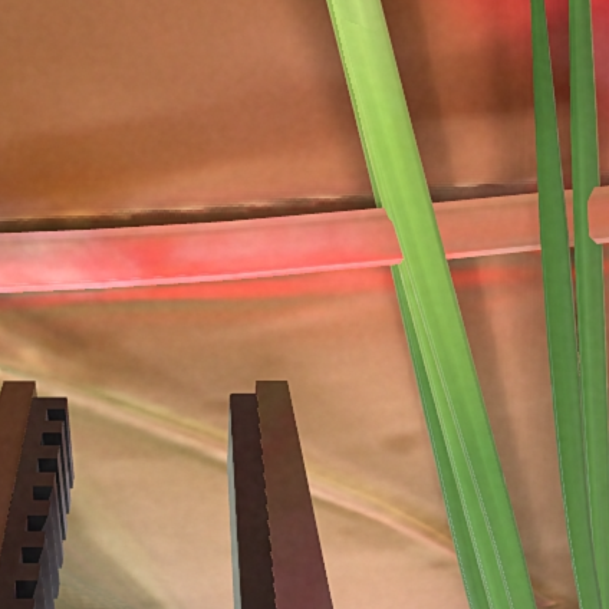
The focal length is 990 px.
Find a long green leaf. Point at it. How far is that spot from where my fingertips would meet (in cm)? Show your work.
Where the fingertips would meet: pixel (146, 427), depth ≈ 11.4 cm
Long green leaf: pixel (443, 325), depth ≈ 16.1 cm
Forward = object depth − fingertip depth = 16.1 − 11.4 = 4.7 cm
Right of the fingertips ≈ 4.6 cm
Down from the fingertips ≈ -1.2 cm
Total distance = √(forward² + right² + down²) = √(4.7² + 4.6² + (-1.2)²) = 6.7 cm
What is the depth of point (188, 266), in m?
0.153
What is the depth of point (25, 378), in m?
0.181
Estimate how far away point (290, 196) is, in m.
0.145
